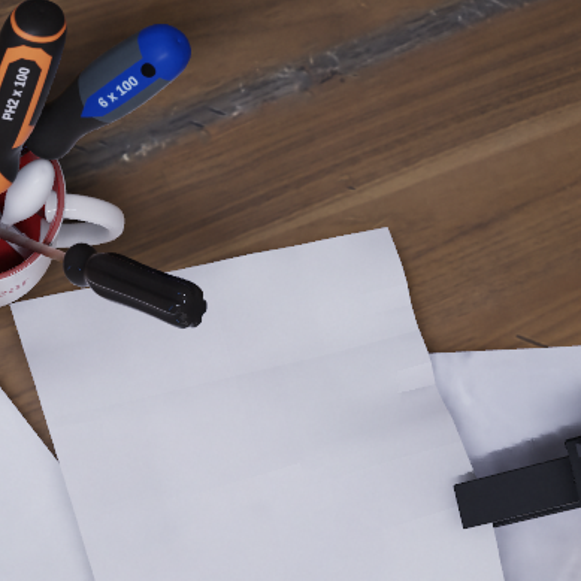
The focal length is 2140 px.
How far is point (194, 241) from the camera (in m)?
1.21
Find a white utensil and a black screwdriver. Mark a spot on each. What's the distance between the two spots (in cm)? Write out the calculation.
White utensil: at (33, 197), depth: about 110.2 cm
Black screwdriver: at (84, 268), depth: about 106.5 cm
Difference across the image: about 4.6 cm
Depth difference = 110.2 - 106.5 = 3.7 cm
Distance = sqrt(difference across the image^2 + depth difference^2) = sqrt(4.6^2 + 3.7^2) = 5.9 cm
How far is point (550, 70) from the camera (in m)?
1.26
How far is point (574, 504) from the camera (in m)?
1.16
